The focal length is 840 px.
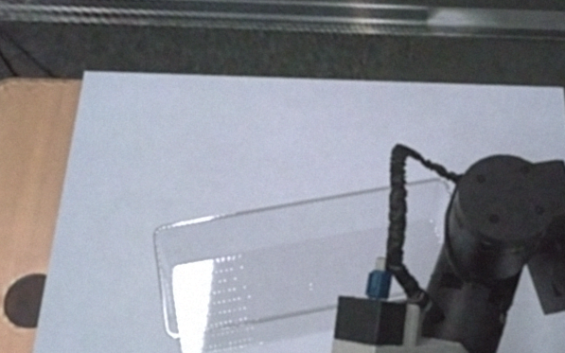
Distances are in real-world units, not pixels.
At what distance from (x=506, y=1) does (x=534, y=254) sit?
1382 mm

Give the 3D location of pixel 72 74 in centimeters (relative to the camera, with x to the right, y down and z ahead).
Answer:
(-42.2, -20.4, 173.0)

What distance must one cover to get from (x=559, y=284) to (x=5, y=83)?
0.63 meters

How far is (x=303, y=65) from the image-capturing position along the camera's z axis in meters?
1.73

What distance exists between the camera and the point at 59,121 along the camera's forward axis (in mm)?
886

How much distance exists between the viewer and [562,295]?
530 mm

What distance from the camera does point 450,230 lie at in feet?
1.67

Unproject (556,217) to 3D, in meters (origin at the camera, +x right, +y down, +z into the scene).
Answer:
(0.158, 0.023, 0.473)

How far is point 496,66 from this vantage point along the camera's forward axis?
1711 mm

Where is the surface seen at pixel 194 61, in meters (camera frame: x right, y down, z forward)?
(-0.178, -0.232, 1.737)

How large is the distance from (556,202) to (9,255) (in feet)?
1.77

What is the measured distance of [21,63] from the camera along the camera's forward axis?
1.75 meters

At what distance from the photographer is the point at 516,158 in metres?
0.49

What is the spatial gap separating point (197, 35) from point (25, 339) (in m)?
1.09

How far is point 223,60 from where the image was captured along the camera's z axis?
68.40 inches

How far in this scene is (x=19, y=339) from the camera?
0.77 m
